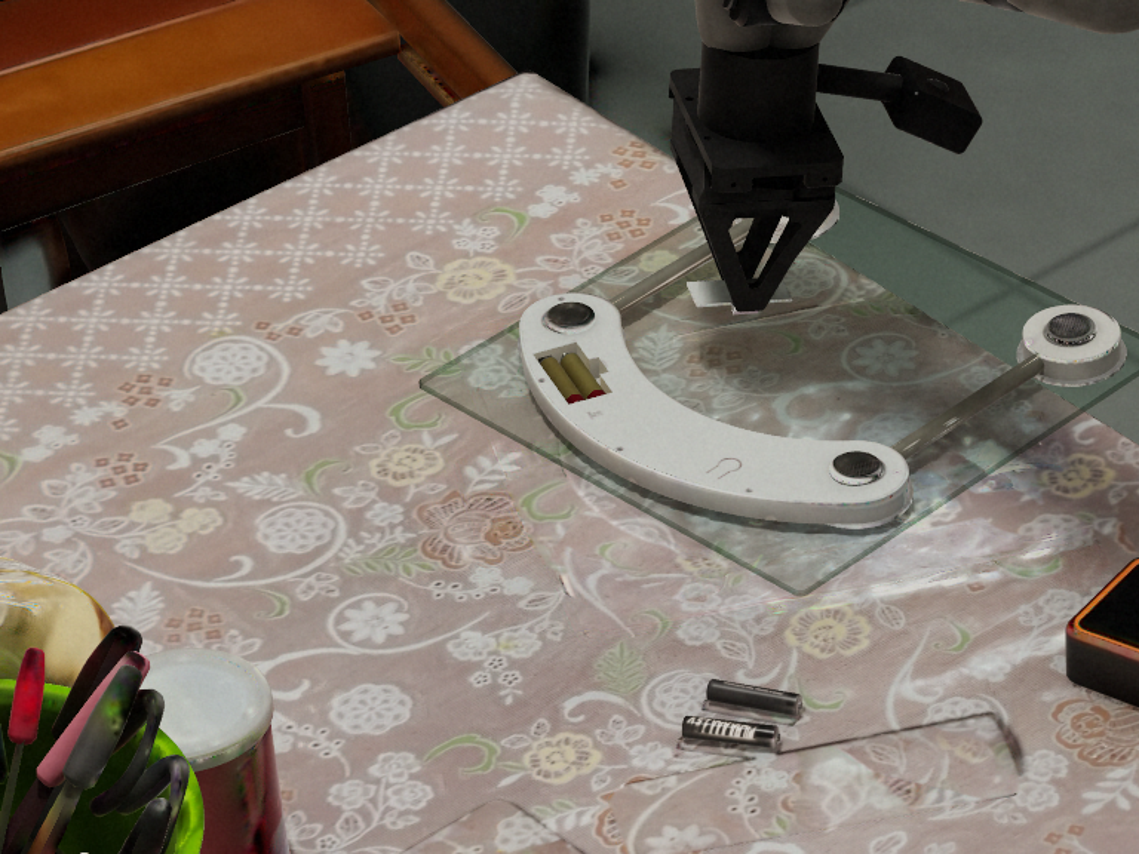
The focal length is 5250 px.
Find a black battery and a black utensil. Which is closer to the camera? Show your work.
Black battery: at (696, 731), depth ≈ 236.5 cm
Black utensil: at (160, 808), depth ≈ 205.3 cm
Compare the depths: 205.3 < 236.5
Answer: black utensil
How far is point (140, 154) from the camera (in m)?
3.67
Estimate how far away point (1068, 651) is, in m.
2.38
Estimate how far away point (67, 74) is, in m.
3.46
